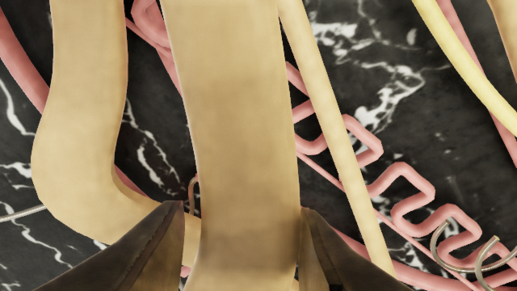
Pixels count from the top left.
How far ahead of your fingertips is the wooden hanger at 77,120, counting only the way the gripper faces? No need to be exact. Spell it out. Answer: six centimetres
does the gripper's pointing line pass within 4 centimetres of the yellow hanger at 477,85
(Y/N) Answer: N
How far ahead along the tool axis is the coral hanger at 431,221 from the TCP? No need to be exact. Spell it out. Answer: six centimetres
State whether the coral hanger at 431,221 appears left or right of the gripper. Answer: right
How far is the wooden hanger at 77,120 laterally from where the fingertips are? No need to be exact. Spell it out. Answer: seven centimetres to the left
